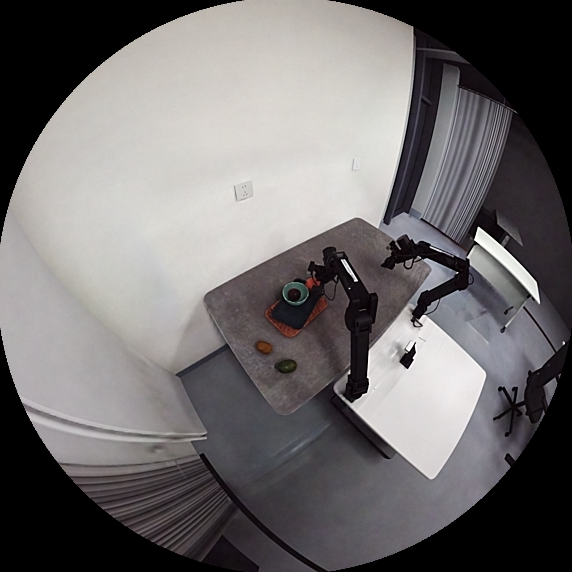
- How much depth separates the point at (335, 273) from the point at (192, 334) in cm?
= 45.7
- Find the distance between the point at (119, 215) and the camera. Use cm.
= 52.9
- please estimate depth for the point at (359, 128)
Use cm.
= 93.7
